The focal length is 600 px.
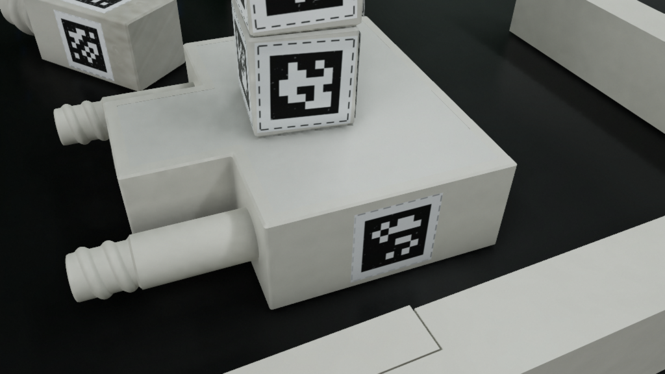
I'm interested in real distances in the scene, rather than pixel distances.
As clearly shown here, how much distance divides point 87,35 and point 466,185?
16.6 centimetres

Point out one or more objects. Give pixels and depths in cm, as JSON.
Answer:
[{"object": "white pegged block", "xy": [199, 155], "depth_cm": 16.3}, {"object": "white marker cube", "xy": [297, 89], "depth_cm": 16.2}]

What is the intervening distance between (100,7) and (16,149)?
0.064 meters

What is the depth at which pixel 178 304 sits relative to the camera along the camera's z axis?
0.538 ft

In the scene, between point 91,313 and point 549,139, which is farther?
point 549,139

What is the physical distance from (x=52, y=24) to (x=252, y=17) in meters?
0.141

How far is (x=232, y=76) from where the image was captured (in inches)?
7.70

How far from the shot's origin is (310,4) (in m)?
0.148

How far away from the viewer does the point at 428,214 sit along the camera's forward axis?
0.161 metres

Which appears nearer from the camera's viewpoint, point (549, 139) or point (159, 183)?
point (159, 183)

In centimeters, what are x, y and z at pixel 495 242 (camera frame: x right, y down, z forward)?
(5.0, 1.7, 18.5)

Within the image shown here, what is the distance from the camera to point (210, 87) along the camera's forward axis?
190mm

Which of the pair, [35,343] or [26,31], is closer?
[35,343]

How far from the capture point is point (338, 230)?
15.2cm

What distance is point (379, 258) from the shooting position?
0.165 metres

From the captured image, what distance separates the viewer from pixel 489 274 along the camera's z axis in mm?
175

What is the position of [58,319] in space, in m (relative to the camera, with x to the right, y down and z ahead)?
(-0.072, 0.035, 0.159)

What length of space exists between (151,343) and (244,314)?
0.025 m
